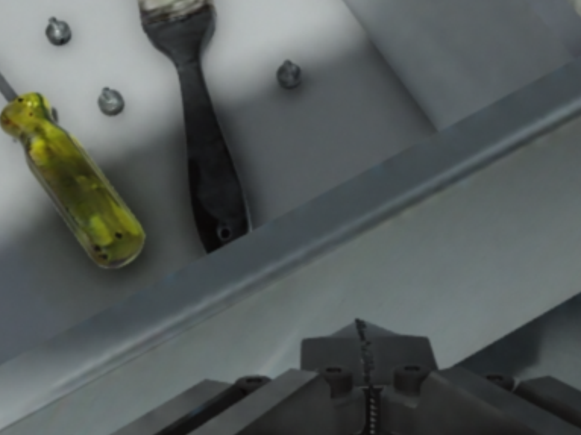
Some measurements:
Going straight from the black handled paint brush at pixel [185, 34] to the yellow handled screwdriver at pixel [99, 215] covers 10.0 cm.
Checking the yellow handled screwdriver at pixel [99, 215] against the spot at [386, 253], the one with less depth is the spot at [386, 253].
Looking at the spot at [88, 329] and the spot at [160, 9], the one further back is the spot at [160, 9].
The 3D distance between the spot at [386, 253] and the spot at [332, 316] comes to 2.9 cm.
